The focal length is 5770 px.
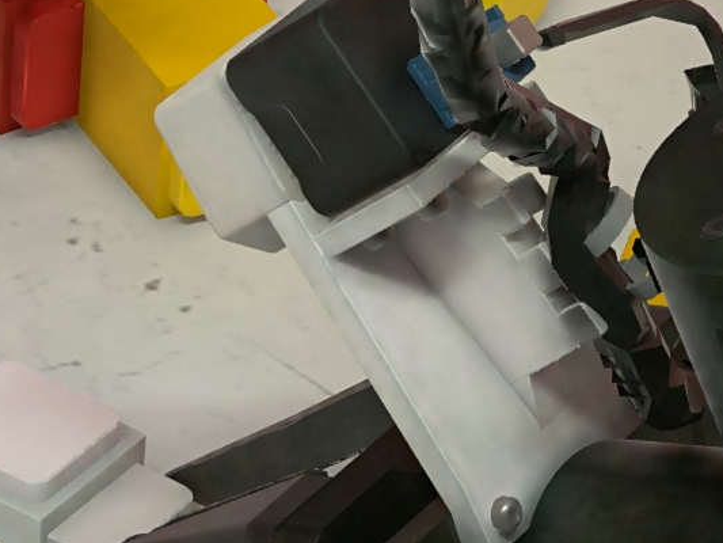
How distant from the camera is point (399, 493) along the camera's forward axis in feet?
3.101

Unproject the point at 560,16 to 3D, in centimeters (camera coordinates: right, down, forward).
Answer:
(4.1, -5.3, 119.7)

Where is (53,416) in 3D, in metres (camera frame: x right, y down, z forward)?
(-0.054, 0.026, 1.017)

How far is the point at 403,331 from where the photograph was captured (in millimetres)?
929

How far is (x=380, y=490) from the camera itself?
0.942 metres

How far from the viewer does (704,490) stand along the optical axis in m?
0.922

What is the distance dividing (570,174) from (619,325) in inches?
1.06

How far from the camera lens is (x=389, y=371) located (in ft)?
3.033

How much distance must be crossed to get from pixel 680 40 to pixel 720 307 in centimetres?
35.0

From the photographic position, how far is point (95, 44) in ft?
3.718

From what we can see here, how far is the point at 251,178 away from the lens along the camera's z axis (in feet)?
3.049

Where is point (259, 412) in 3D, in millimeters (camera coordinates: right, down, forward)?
(-19, 26, 1079)

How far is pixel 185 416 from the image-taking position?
1076 millimetres

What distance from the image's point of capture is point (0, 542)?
1.010 meters

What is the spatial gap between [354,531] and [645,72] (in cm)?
26.5
